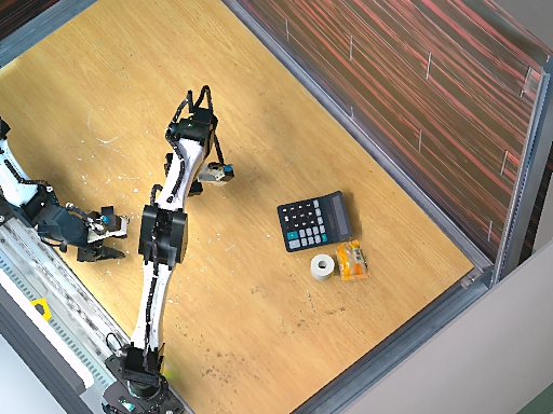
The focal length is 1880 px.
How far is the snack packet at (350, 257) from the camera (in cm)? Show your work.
Physical size ≈ 8.7 cm
Edges: (346, 243), (356, 279)
Size in pixels = √((356 - 346)² + (279 - 243)²) = 37 px
Depth = focal length × physical size / size in pixels = 1880 × 8.7 / 37 = 442.1 cm
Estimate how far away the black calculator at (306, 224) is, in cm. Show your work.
Physical size ≈ 15.2 cm
Edges: (281, 231), (347, 214)
Size in pixels = √((347 - 281)² + (231 - 214)²) = 68 px
Depth = focal length × physical size / size in pixels = 1880 × 15.2 / 68 = 420.2 cm
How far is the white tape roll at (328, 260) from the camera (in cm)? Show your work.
Physical size ≈ 6.0 cm
Edges: (322, 254), (322, 281)
Size in pixels = 281 - 254 = 27 px
Depth = focal length × physical size / size in pixels = 1880 × 6.0 / 27 = 417.8 cm
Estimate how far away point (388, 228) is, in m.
4.241
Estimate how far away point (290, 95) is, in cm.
438.9
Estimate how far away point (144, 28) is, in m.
4.469
